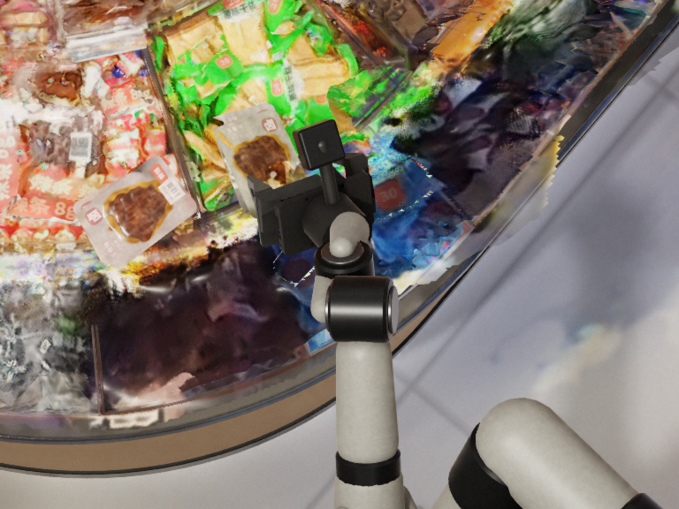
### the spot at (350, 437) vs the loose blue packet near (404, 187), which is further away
the loose blue packet near (404, 187)

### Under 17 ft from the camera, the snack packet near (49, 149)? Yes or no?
yes

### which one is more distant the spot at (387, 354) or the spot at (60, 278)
the spot at (60, 278)

